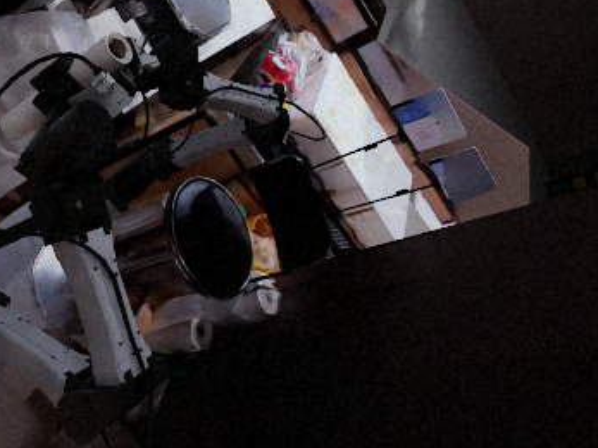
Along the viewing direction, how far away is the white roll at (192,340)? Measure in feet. Approximately 6.5 feet.
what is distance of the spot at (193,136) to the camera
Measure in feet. About 4.1 feet from the camera.
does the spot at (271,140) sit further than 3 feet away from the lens yes
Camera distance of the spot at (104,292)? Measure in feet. Close to 2.1 feet.
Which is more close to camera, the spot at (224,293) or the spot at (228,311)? Looks like the spot at (224,293).
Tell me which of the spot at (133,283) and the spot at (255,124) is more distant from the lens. The spot at (133,283).
